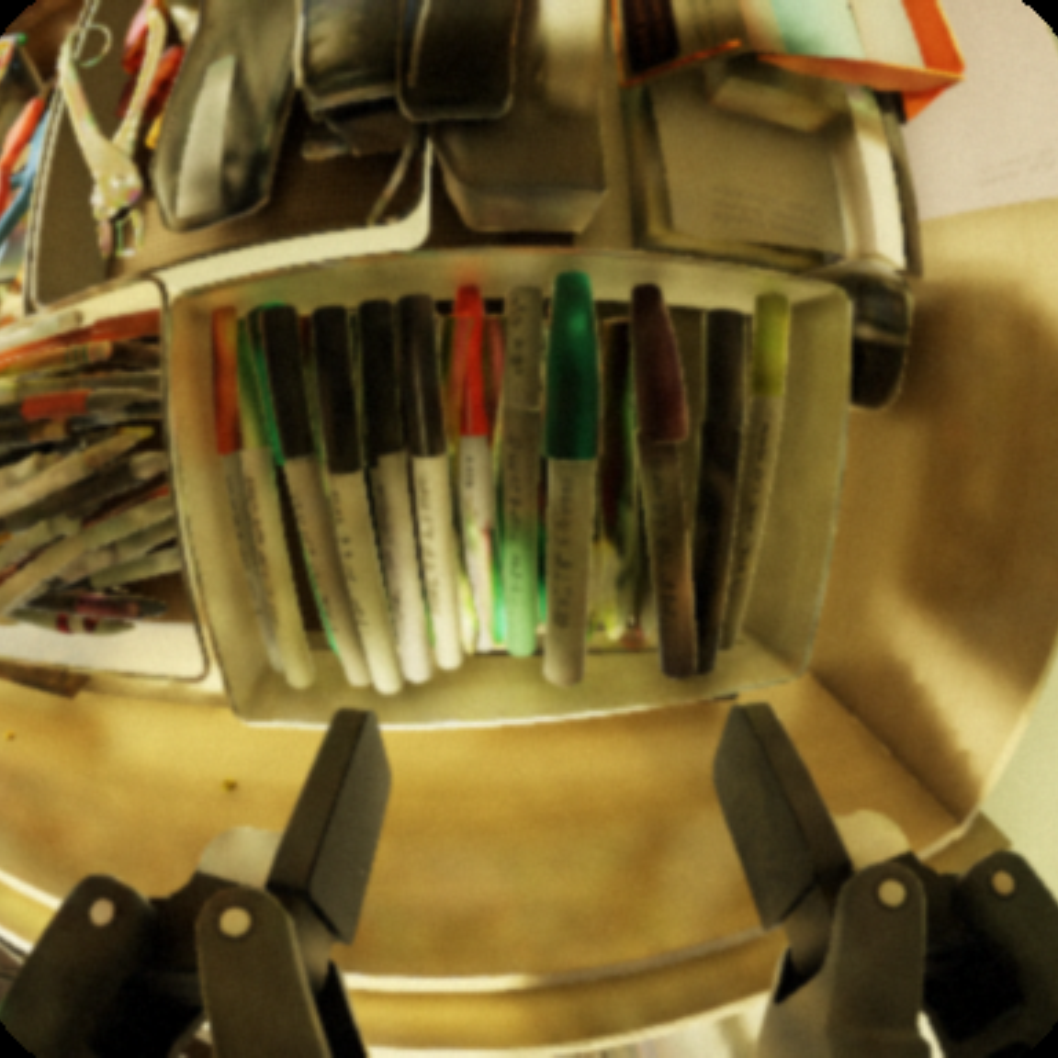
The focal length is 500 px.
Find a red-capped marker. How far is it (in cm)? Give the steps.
Pixel: (469, 436)
Edge pixels: (471, 284), (478, 523)
Apparent size = √((478 - 471)² + (523 - 284)²) = 239 px
True size ≈ 8.2 cm
Distance = focal length · true size / apparent size = 500 · 8.2 / 239 = 17.2 cm
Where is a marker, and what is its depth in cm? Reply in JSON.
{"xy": [673, 574], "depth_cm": 16.1}
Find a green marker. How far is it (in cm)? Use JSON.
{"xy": [571, 494], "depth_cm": 15.0}
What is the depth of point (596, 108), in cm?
11.7
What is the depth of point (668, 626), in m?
0.166
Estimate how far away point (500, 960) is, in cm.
10.6
